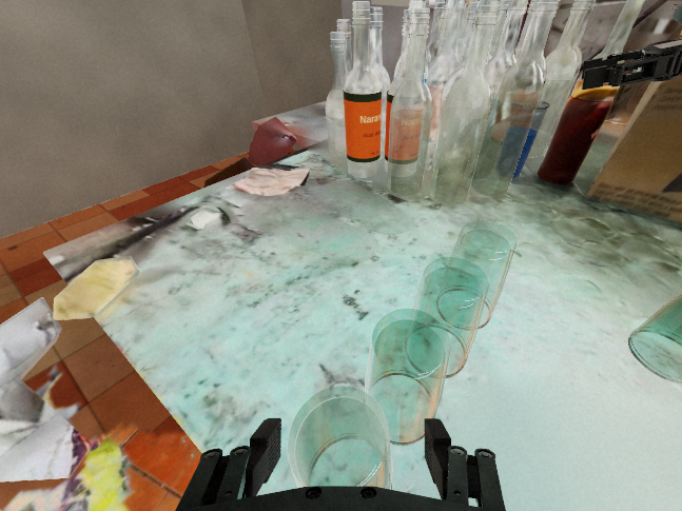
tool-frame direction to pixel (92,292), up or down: up
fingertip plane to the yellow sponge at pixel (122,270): 223 millimetres
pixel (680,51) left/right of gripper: right
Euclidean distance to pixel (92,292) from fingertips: 379 millimetres
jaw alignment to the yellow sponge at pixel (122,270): left by 306 millimetres; up by 91 millimetres
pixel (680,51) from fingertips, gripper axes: right by 299 millimetres; up by 291 millimetres; forward by 119 millimetres
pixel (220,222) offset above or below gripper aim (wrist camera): up by 175 millimetres
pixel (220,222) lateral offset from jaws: left by 242 millimetres
